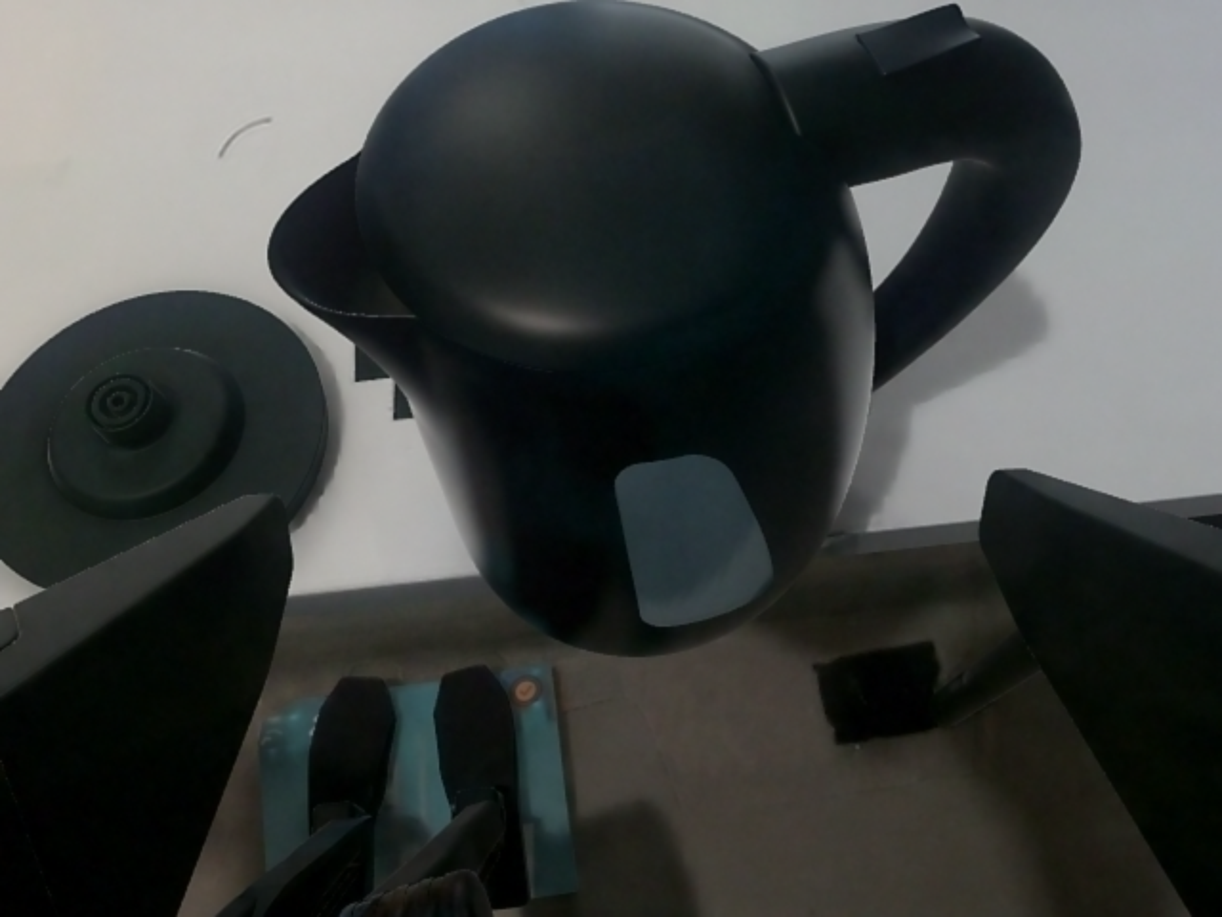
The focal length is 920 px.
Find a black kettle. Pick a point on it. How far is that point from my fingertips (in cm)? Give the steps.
Where the fingertips would meet: at (643, 522), depth ~ 11.5 cm
Black kettle: at (623, 482), depth ~ 22.9 cm
Forward = object depth - fingertip depth = 22.9 - 11.5 = 11.4 cm
Right of the fingertips ~ -0.1 cm
Down from the fingertips ~ -0.2 cm
Straight-line distance = sqrt(forward**2 + right**2 + down**2) = sqrt(11.4**2 + (-0.1)**2 + (-0.2)**2) = 11.4 cm
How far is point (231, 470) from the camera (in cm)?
38.9
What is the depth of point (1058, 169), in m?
0.26
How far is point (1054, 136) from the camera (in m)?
0.24
